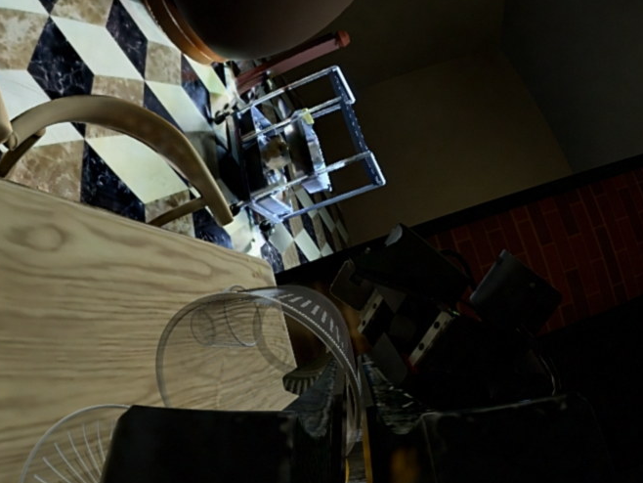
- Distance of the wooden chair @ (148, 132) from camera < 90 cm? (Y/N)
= Y
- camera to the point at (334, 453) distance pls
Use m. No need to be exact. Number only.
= 0.07
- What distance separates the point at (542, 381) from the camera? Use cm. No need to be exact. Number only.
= 26
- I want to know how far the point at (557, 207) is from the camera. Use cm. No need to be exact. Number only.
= 115
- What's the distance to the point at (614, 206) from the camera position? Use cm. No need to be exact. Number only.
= 106
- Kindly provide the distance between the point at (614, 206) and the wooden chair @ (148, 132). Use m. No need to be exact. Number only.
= 1.57
